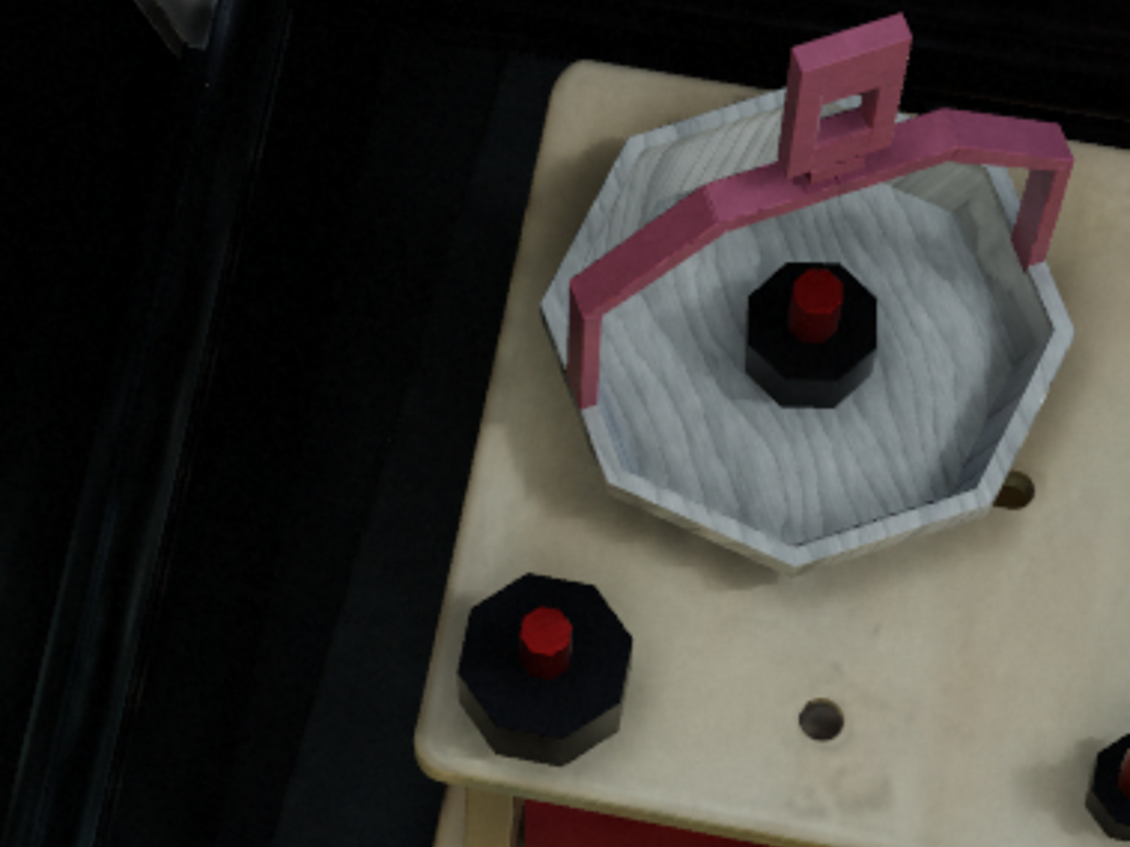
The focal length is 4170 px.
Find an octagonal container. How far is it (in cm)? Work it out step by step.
Position in the image: (672, 422)
Endpoints: (605, 178), (1043, 397)
Span in pixels = √((1043 - 605)² + (397 - 178)²) = 490 px
True span ≈ 9.2 cm
Distance = focal length · true span / span in pixels = 4170 · 9.2 / 490 = 78.3 cm
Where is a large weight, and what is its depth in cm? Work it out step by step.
Position in the image: (541, 636)
Endpoints: (527, 759), (561, 578)
Span in pixels = √((561 - 527)² + (759 - 578)²) = 184 px
True span ≈ 3.4 cm
Distance = focal length · true span / span in pixels = 4170 · 3.4 / 184 = 77.1 cm
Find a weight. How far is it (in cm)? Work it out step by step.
Position in the image: (785, 320)
Endpoints: (746, 335), (876, 335)
Span in pixels = 876 - 746 = 130 px
True span ≈ 2.4 cm
Distance = focal length · true span / span in pixels = 4170 · 2.4 / 130 = 77.0 cm
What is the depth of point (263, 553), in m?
0.912
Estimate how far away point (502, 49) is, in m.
0.948
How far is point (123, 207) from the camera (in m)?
0.942
